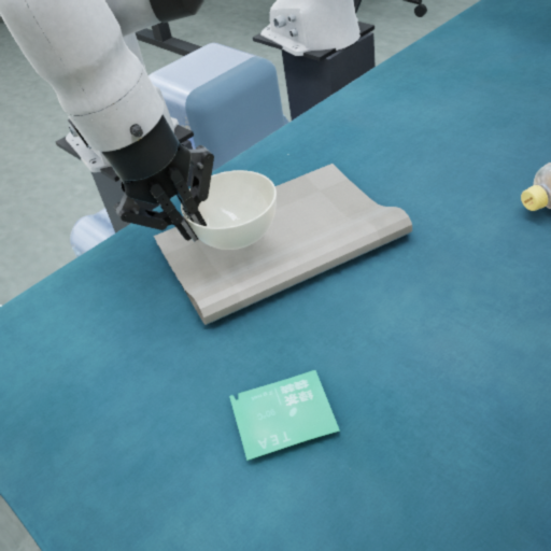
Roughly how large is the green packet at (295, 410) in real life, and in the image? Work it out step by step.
Real size ≈ 9.9 cm
Opposite edges: (238, 428), (327, 400)
Size in the image = √((327 - 238)² + (428 - 400)²) = 93 px
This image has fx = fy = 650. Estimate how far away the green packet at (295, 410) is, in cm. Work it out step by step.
Distance = focal length · real size / size in the image = 650 · 9.9 / 93 = 69.2 cm
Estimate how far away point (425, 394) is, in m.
0.691
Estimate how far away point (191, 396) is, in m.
0.734
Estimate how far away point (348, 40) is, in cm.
132.9
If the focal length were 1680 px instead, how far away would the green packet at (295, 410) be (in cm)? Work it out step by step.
Distance = focal length · real size / size in the image = 1680 · 9.9 / 93 = 178.8 cm
